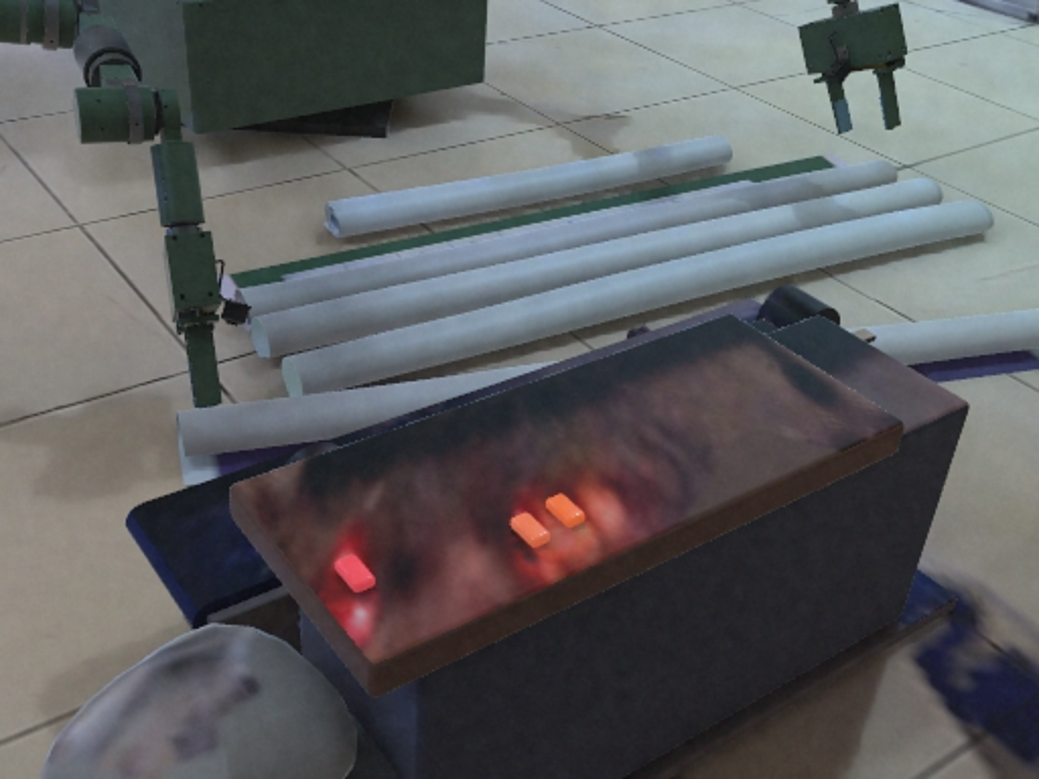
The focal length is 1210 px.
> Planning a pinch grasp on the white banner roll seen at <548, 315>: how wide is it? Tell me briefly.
Just about 0.05 meters.
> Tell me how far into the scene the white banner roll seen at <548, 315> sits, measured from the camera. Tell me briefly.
I'd say 1.41 meters.
